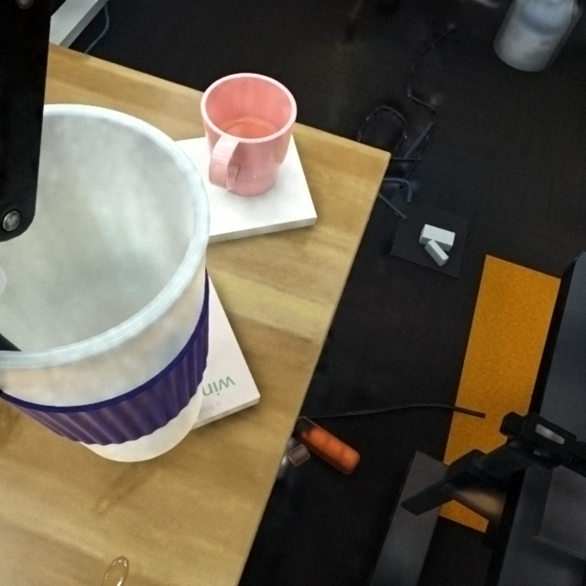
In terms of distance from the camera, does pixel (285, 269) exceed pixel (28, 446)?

Yes.

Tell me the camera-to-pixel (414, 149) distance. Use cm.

142.3

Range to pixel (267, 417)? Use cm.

33.5

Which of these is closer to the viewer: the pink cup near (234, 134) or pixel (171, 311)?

pixel (171, 311)

